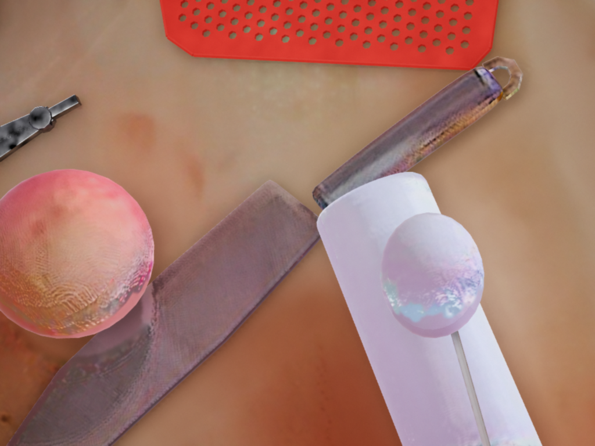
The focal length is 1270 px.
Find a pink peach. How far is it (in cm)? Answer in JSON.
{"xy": [79, 225], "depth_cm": 53.0}
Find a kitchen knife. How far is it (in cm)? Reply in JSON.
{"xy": [115, 388], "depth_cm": 57.5}
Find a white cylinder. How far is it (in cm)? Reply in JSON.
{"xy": [430, 292], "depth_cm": 44.2}
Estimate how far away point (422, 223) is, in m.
0.451
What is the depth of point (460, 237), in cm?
44.9
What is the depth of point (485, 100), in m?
0.555
